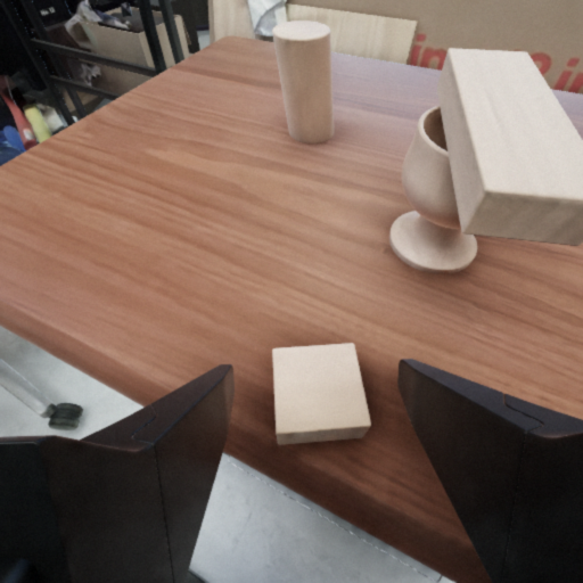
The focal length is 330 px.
> Give me the range from the camera to the spot at pixel x=580, y=203. (in cm) Roughly is fine.
7 cm.
> Give me the range from the camera to the spot at pixel x=274, y=137. (in cm) Roughly is fine.
23 cm.
> Give the depth of the wooden rectangular block @ x=536, y=200 relative to the camera. (in cm) Roughly is fine.
8 cm.
> From this vantage point, how far off is the wooden cylinder @ x=302, y=59 (cm)? Roughly is fine.
18 cm.
> Give me the range from the camera to the spot at pixel x=561, y=401. (in cm) Roughly is fine.
12 cm.
